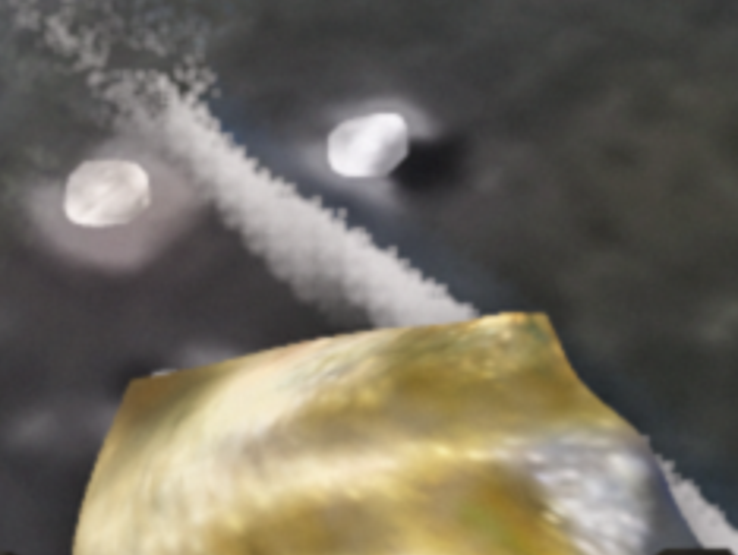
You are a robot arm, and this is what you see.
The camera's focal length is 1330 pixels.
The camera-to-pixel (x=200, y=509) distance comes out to 0.305 m.
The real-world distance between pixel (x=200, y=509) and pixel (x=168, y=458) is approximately 0.016 m.
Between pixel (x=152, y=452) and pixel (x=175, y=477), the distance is 0.009 m.
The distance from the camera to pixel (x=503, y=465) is 0.302 m.
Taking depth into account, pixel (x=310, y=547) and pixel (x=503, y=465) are 0.047 m apart.
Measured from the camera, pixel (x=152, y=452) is 0.316 m away.
